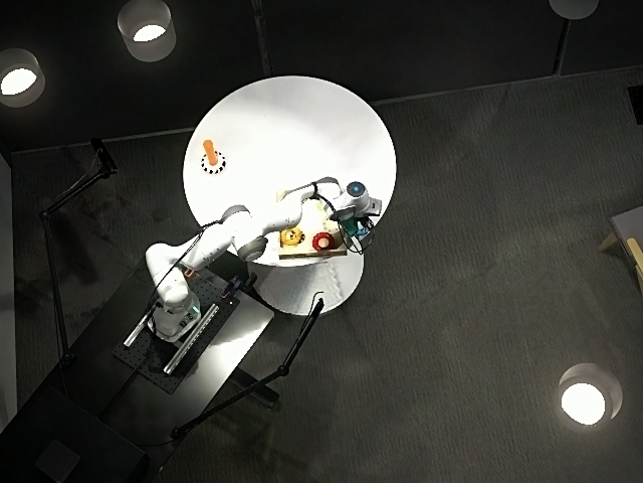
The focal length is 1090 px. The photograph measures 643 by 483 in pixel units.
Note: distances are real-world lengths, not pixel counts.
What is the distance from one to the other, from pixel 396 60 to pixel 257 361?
1690 millimetres

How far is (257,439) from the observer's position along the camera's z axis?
206.31 inches

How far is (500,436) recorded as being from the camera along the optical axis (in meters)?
5.19

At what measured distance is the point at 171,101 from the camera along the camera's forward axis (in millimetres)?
5665

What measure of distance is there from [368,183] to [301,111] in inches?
17.89

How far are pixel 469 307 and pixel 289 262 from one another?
4.433 feet

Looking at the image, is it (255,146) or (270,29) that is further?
(270,29)

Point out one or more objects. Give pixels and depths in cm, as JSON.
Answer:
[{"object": "orange post", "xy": [211, 156], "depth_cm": 454.0}]

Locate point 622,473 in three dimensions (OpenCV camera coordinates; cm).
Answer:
(140.7, 108.3, 509.6)

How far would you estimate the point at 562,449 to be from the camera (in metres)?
5.15

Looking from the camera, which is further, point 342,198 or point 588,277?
point 588,277

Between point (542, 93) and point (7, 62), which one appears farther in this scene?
point (542, 93)

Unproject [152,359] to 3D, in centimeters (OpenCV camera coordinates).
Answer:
(-66.8, 46.6, 429.8)

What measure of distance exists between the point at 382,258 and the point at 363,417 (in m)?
0.84

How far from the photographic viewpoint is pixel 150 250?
13.224ft

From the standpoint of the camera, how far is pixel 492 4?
207.56 inches

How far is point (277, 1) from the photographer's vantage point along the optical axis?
5.03 m

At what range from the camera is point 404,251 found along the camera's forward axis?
5.60 meters
